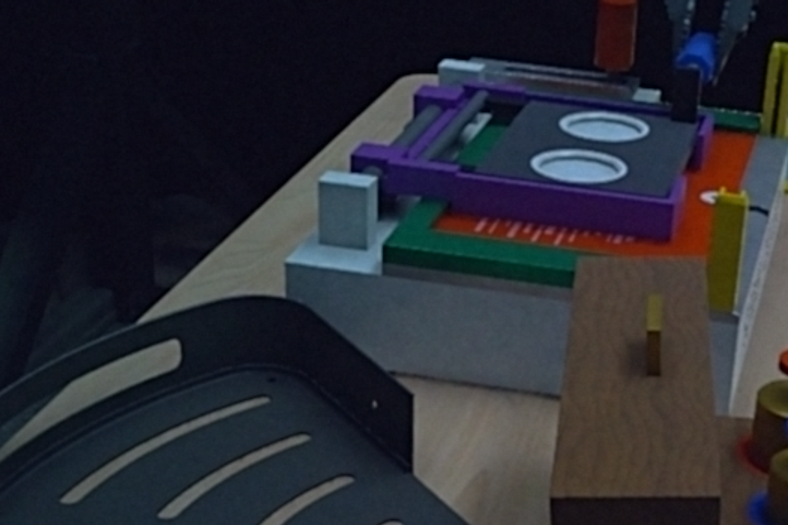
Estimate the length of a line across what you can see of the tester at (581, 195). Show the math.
Physical size: about 21.5 cm
Endpoints: (349, 161), (778, 224)
Size in the image = sqrt((778 - 349)^2 + (224 - 161)^2) = 434 px
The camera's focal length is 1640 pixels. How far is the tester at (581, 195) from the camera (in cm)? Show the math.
Distance from the camera = focal length * physical size / size in the image = 1640 * 21.5 / 434 = 81.2 cm
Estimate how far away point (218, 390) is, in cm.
73.8
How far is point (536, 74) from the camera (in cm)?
103.1
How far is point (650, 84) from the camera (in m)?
2.071
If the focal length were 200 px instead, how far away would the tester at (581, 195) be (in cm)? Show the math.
Distance from the camera = focal length * physical size / size in the image = 200 * 21.5 / 434 = 9.9 cm
